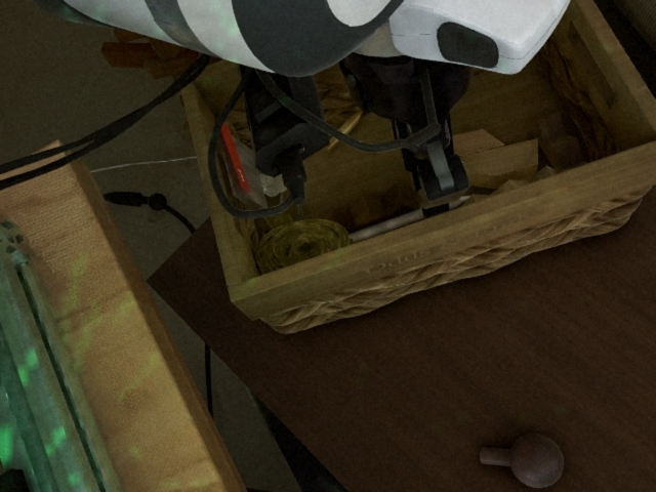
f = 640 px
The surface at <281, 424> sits 38.8 inches from the camera.
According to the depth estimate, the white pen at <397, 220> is 20.9 inches from the camera.
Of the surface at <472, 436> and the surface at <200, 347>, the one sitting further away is the surface at <200, 347>.
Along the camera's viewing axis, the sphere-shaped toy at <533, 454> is 17.0 inches out.
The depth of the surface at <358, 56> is 14.1 inches.
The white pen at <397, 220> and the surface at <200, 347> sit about 28.9 inches from each other.
